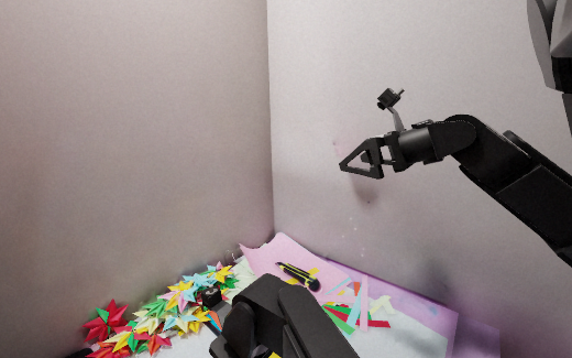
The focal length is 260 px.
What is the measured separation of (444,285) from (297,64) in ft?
2.37

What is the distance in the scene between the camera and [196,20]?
0.62 meters

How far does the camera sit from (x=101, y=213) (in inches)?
20.68

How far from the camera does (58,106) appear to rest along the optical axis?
443mm

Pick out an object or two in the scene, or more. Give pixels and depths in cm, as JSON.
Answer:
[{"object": "large pink paper sheets", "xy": [276, 250], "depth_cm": 89.0}]

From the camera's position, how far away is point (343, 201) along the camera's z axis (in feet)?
2.58

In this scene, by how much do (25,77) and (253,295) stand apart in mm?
514

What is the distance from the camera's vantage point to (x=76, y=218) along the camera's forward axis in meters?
0.49

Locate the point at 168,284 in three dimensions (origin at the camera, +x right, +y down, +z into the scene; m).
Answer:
(-0.311, 0.276, 0.675)

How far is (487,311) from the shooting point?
2.038 feet

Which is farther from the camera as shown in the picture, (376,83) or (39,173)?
(376,83)

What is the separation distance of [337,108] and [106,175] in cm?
59.7

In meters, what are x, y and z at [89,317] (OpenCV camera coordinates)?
(-0.419, 0.293, 0.539)

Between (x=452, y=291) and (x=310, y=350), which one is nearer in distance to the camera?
(x=310, y=350)

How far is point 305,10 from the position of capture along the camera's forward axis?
2.385 ft

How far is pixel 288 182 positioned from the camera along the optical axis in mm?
900

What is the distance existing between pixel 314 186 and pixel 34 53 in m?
0.71

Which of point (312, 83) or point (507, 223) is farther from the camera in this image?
point (312, 83)
